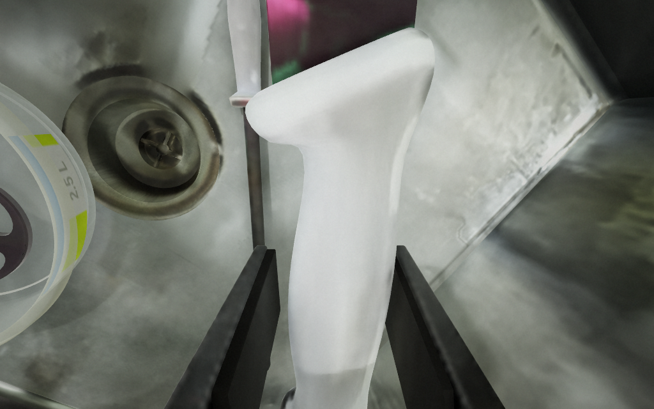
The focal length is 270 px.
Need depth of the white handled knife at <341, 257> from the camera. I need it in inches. 3 in
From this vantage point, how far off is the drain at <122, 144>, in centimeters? 26 cm
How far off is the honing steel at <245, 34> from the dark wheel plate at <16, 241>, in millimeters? 249 mm
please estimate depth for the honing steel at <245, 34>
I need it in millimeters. 196 mm
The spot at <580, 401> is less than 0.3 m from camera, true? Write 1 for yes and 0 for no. 1
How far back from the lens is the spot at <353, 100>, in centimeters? 6 cm
